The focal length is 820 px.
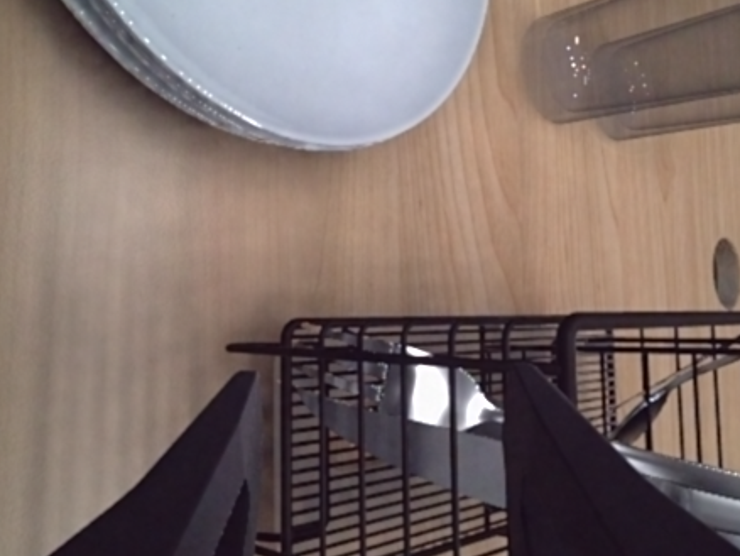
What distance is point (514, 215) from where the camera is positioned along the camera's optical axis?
0.393 m

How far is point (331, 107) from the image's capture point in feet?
0.919

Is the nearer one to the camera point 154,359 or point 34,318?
point 34,318

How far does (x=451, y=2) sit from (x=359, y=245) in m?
0.107

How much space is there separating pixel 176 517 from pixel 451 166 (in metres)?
0.298

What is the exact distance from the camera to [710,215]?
554 millimetres

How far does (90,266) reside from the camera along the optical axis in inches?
9.48

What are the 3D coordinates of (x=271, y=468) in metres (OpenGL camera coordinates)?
(-0.034, -0.065, -0.285)

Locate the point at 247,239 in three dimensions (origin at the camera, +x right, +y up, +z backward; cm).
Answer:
(-4.2, 1.3, -28.1)

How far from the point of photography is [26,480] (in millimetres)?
226

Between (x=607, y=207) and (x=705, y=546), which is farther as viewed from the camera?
(x=607, y=207)

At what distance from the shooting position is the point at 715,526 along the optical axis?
0.233 m

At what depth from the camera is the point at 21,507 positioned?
22.5 cm

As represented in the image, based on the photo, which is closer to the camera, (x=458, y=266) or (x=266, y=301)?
(x=266, y=301)

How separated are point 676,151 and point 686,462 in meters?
0.329

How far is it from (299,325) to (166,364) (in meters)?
0.044

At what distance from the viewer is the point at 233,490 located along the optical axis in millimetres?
97

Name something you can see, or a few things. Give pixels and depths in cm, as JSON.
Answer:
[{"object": "black wire cutlery basket", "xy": [382, 512], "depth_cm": 30.6}]
